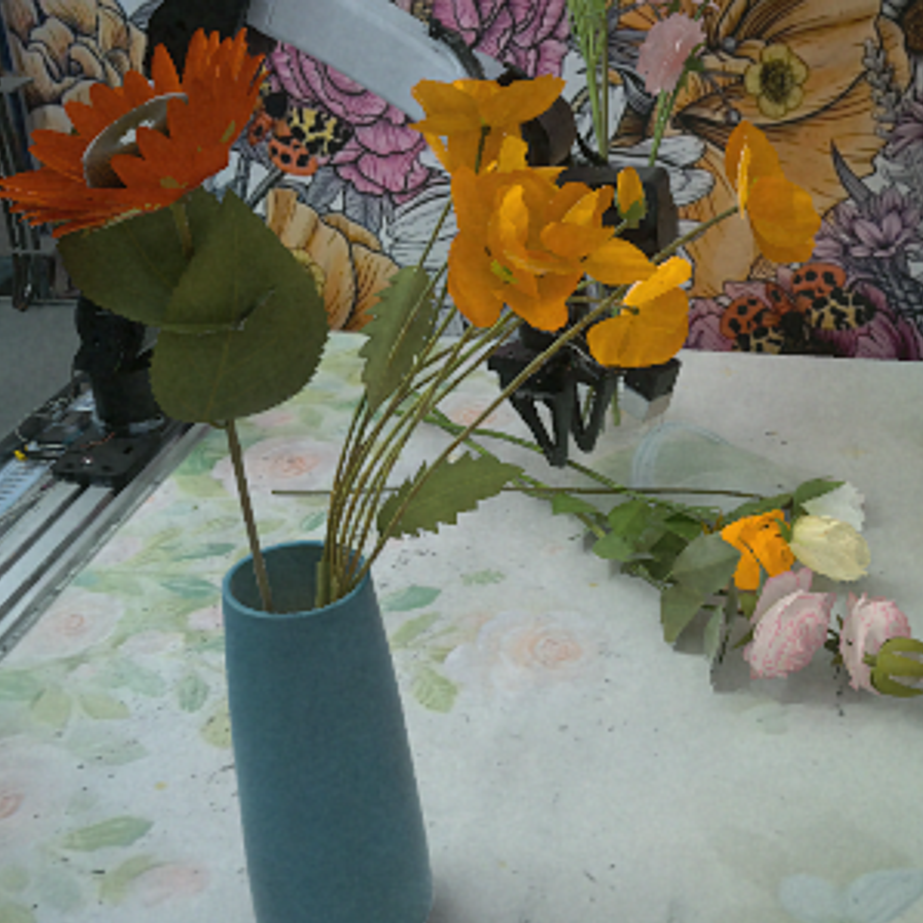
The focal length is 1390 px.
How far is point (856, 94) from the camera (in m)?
1.30
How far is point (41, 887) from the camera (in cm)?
78.2
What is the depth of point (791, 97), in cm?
130.9
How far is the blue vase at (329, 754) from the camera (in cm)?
66.4
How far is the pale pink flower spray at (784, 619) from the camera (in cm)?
91.9
